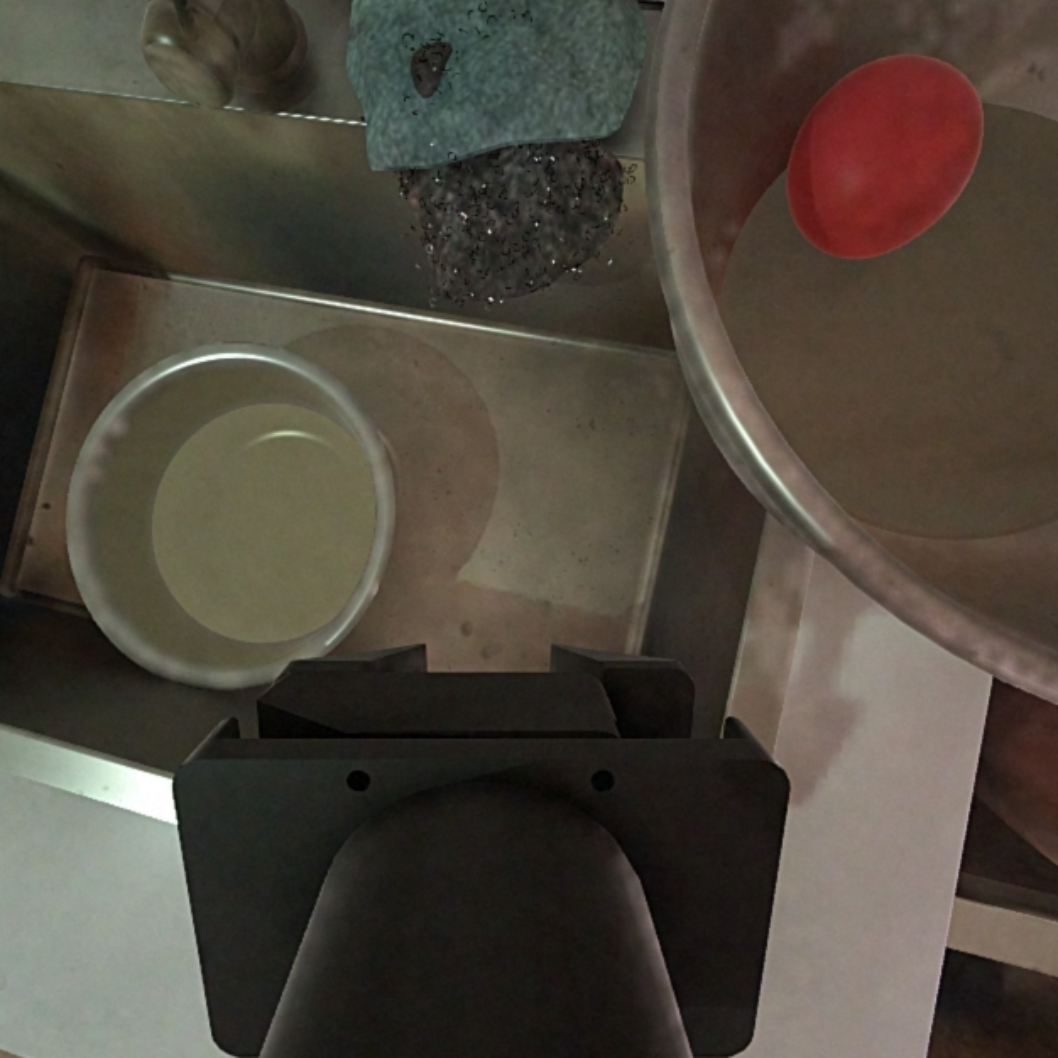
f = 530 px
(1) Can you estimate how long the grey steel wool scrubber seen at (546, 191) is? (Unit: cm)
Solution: Around 10.4 cm.
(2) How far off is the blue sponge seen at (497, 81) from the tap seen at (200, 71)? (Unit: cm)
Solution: Around 13.7 cm.
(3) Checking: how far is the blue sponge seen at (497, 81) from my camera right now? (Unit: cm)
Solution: Around 23.6 cm.
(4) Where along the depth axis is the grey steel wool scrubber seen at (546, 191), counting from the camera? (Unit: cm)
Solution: Around 25.6 cm.
